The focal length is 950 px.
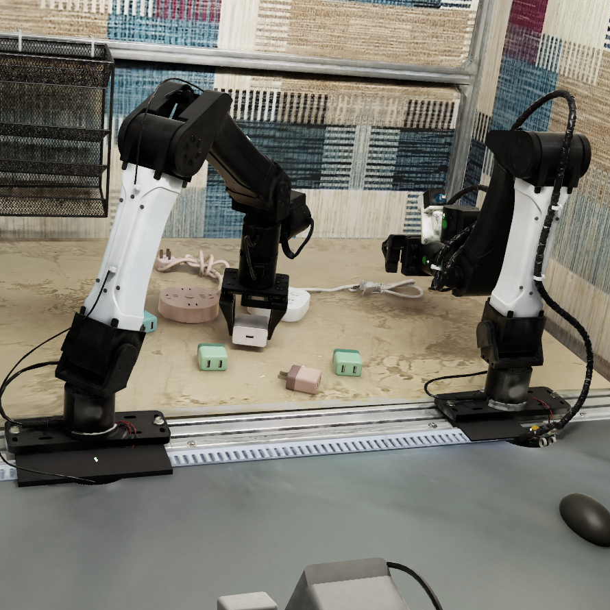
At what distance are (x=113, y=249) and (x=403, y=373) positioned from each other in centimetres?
55.0

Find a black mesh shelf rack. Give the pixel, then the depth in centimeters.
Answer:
(107, 60), 171.5 centimeters

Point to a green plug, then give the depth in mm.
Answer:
(351, 360), 1454 mm

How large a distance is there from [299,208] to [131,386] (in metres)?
0.373

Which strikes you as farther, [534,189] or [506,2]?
[506,2]

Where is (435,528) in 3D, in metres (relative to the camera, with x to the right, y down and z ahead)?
(0.154, 0.264, 1.114)

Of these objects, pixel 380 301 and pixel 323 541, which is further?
pixel 380 301

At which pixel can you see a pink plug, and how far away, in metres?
[299, 376], 1.385 metres

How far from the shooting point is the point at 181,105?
1.196m

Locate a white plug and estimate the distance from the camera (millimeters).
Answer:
(248, 323), 1494 millimeters

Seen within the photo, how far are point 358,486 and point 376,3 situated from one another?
3.685 ft

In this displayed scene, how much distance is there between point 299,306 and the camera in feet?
5.305

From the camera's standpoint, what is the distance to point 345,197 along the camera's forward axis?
2083 mm

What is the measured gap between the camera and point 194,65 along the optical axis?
1.862 metres

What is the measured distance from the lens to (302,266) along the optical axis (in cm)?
188.6

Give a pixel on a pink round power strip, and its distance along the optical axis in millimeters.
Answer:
(190, 299), 1589 millimeters

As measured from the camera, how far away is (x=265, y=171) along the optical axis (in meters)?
1.323

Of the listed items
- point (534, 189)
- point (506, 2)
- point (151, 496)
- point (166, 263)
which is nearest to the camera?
point (151, 496)

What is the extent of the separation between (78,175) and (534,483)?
41.95 inches

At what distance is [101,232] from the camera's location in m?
1.926

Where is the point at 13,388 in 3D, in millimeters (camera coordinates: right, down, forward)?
(-402, 116, 1306)

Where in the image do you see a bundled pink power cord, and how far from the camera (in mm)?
(166, 261), 1758 mm

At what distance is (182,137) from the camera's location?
1.119 m
